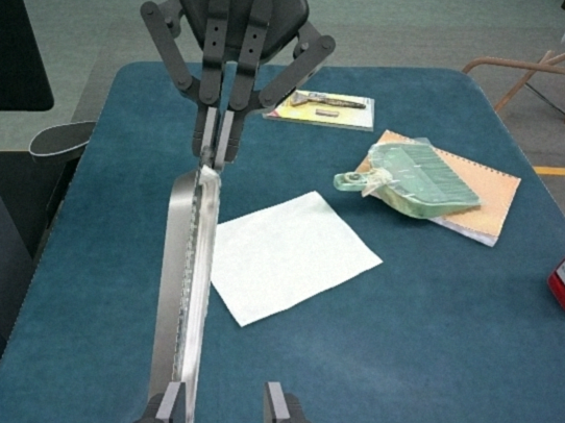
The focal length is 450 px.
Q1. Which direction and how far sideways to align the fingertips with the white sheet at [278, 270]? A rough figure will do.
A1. right 6 centimeters

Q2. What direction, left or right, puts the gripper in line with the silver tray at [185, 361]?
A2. left

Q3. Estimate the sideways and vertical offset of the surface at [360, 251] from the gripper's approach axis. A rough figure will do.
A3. right 17 centimeters and up 3 centimeters

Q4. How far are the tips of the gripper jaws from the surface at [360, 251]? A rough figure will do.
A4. about 43 centimeters

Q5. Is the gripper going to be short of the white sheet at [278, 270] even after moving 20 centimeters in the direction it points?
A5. yes

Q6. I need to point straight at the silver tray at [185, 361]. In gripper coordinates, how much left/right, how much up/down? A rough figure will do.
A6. left 4 centimeters and down 5 centimeters

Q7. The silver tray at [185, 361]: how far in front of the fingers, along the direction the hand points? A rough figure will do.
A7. about 19 centimeters

